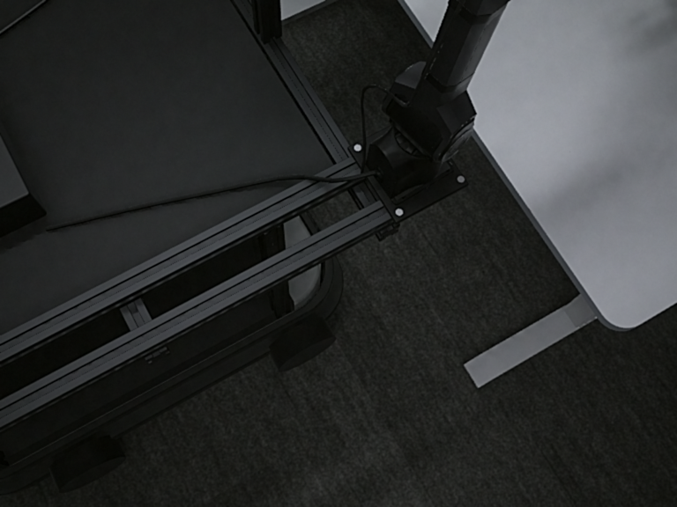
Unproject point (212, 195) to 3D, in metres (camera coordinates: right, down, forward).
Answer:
(-0.166, -0.076, 1.037)

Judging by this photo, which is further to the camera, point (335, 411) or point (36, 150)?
point (335, 411)

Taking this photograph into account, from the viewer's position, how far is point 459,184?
102.0 centimetres

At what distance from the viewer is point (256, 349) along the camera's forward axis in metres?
1.636

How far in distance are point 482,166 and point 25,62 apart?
1124 mm

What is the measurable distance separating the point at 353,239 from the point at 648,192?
0.411 meters

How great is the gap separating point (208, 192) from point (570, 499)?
1.085 metres

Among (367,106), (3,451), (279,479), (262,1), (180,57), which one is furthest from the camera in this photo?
(367,106)

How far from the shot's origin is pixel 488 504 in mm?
1643

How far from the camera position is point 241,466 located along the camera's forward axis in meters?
1.650

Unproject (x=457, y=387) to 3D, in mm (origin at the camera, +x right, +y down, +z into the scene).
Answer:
(259, 294, 1720)

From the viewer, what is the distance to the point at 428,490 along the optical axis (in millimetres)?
1648

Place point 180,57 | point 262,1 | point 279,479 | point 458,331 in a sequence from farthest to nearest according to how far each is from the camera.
point 458,331, point 279,479, point 180,57, point 262,1

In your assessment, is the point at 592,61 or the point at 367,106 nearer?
the point at 592,61

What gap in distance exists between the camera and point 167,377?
1502 millimetres

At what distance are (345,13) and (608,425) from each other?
1.187 metres

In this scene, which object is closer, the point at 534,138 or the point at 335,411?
the point at 534,138

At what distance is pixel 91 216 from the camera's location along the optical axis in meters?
1.014

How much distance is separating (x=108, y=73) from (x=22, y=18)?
0.499 ft

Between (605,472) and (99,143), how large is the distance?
1243mm

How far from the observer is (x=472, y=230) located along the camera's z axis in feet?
6.045

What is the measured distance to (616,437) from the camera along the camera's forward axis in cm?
169.8

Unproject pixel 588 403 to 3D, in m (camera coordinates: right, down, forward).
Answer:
(0.546, 0.328, 1.719)
